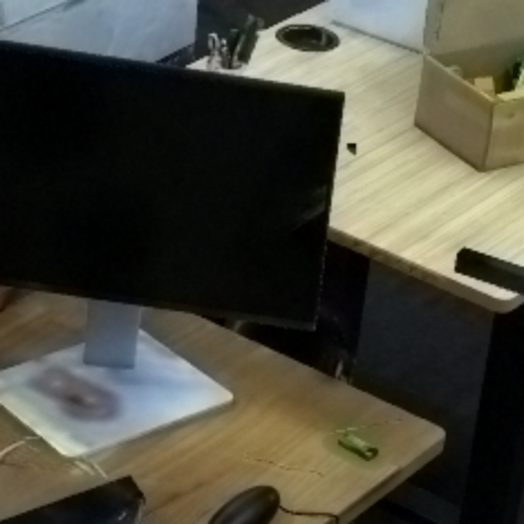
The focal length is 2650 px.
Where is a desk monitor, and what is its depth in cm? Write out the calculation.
Location: (113, 198)
Edge pixels: (67, 459), (124, 58)
Size in the image = sqrt((124 - 67)^2 + (459 - 58)^2) = 405 px
Physical size: about 50.8 cm
Depth = focal length * physical size / size in the image = 2650 * 50.8 / 405 = 332.4 cm
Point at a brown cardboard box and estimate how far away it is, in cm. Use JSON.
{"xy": [480, 10], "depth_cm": 368.5}
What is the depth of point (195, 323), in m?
3.560
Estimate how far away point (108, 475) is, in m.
3.214
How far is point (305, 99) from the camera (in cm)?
313.9
